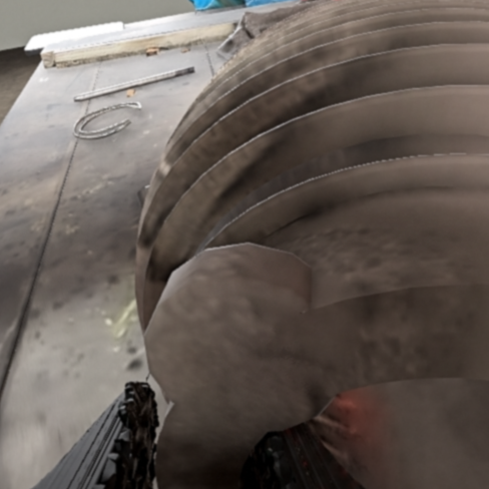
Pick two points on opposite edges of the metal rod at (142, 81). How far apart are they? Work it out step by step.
Real size ≈ 12.9 cm
Opposite edges: (74, 99), (194, 69)
Apparent size = √((194 − 74)² + (99 − 69)²) = 124 px
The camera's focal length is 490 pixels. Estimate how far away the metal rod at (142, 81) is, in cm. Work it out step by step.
Distance = focal length × real size / apparent size = 490 × 12.9 / 124 = 51.0 cm
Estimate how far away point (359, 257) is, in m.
0.06
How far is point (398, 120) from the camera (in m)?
0.08
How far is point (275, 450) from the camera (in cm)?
6.8
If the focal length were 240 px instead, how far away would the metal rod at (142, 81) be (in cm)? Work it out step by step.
Distance = focal length × real size / apparent size = 240 × 12.9 / 124 = 25.0 cm
